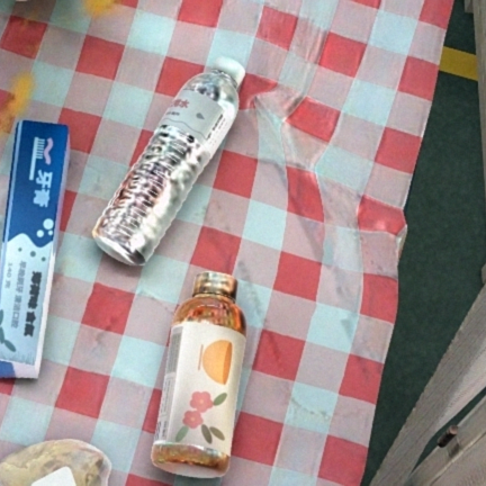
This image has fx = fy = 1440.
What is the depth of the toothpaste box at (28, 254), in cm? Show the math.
True size ≈ 23.1 cm
Opposite edges: (14, 376), (44, 122)
Size in the image = √((44 - 14)² + (376 - 122)²) = 256 px
Distance = focal length × true size / size in the image = 1440 × 23.1 / 256 = 129.9 cm
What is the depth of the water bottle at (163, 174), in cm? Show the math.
True size ≈ 19.8 cm
Opposite edges: (112, 257), (226, 74)
Size in the image = √((226 - 112)² + (257 - 74)²) = 216 px
Distance = focal length × true size / size in the image = 1440 × 19.8 / 216 = 132.0 cm
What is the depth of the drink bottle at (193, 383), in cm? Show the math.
True size ≈ 6.3 cm
Opposite edges: (164, 379), (238, 390)
Size in the image = √((238 - 164)² + (390 - 379)²) = 75 px
Distance = focal length × true size / size in the image = 1440 × 6.3 / 75 = 121.0 cm
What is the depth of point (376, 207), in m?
1.315
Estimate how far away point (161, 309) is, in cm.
129.0
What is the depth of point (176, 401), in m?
1.203
